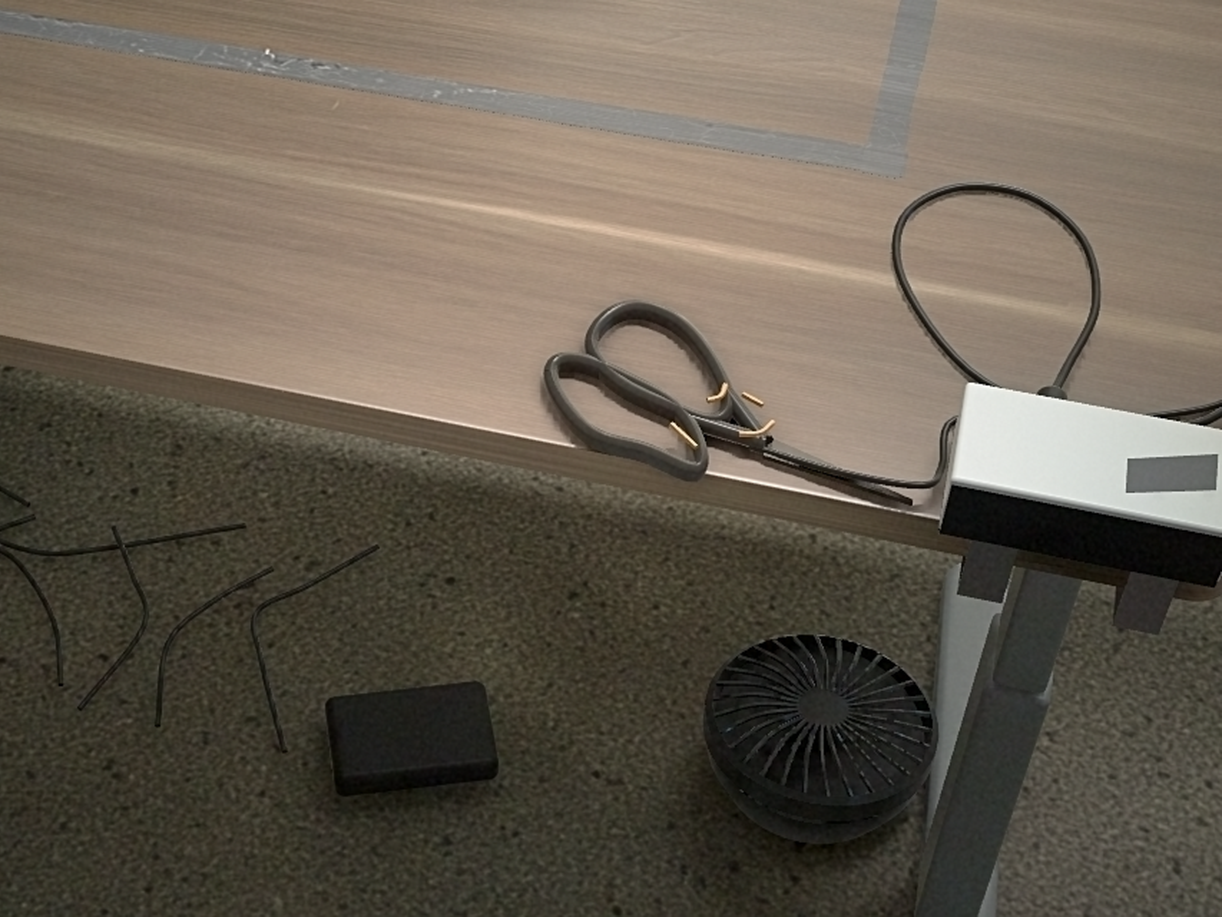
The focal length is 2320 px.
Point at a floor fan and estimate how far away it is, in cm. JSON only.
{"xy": [811, 747], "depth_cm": 206.1}
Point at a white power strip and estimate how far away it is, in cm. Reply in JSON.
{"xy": [1090, 467], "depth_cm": 116.8}
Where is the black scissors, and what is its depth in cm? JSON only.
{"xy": [651, 396], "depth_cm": 123.8}
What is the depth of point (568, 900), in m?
2.02
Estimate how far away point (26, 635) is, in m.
2.21
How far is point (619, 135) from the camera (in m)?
1.40
